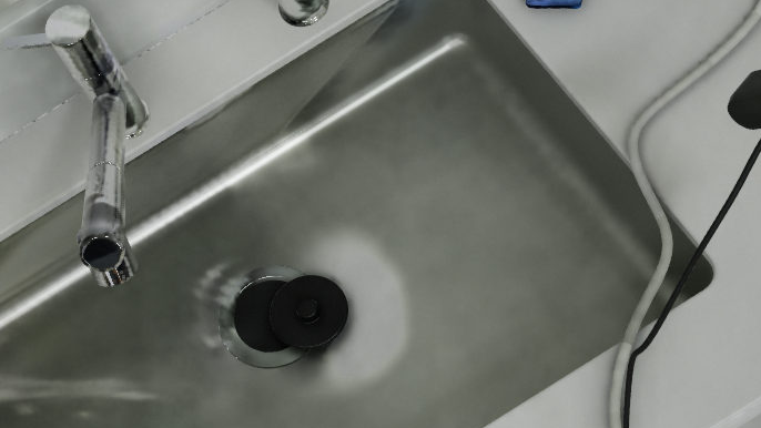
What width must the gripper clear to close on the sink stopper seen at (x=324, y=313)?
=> about 0.08 m
